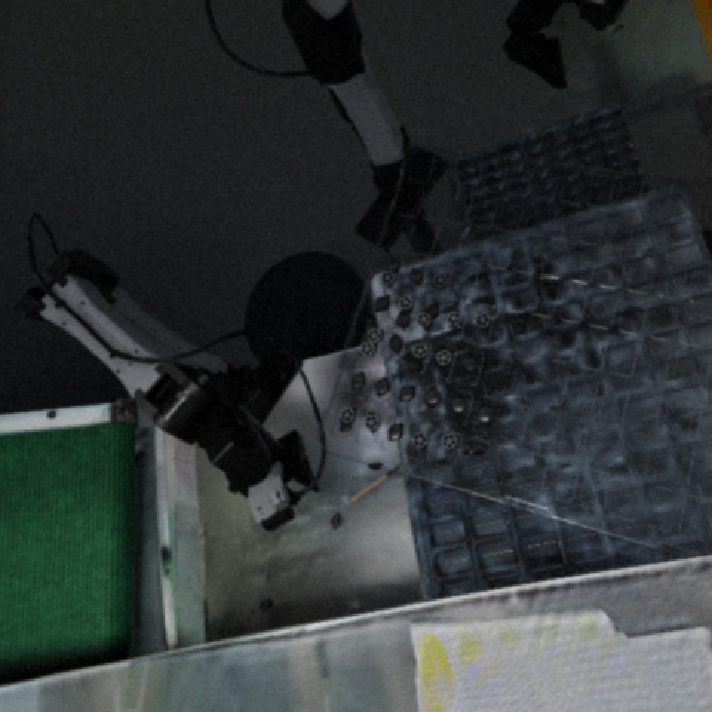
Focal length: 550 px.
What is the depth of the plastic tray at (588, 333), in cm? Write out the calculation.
Actual size ≈ 42.6 cm
Edges: (555, 521), (606, 169)
Size in pixels = √((606 − 555)² + (521 − 169)²) = 356 px
Depth = focal length × actual size / size in pixels = 550 × 42.6 / 356 = 65.8 cm
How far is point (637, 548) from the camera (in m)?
0.586
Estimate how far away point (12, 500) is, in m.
0.820
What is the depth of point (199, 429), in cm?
70.1
